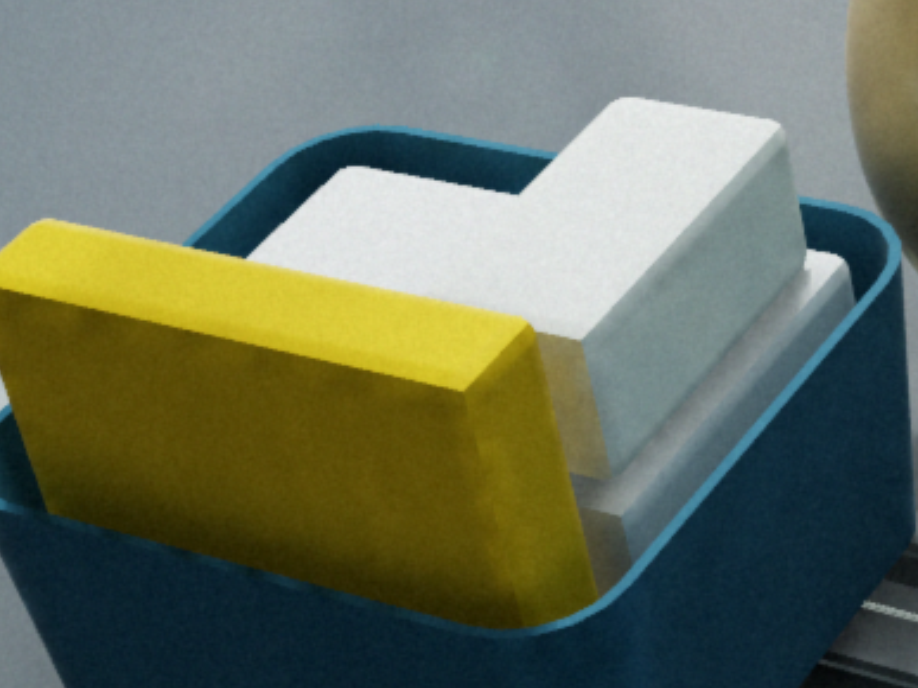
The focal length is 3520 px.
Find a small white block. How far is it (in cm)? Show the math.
Location: (646, 264)
Endpoints: (545, 168), (727, 350)
Apparent span = sqrt((727 - 545)^2 + (350 - 168)^2) = 257 px
Physical span: about 4.1 cm
Distance from the camera = focal length * physical span / apparent span = 3520 * 4.1 / 257 = 56.2 cm
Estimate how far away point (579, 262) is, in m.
0.535
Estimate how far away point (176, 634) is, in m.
0.556
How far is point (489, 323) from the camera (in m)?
0.507
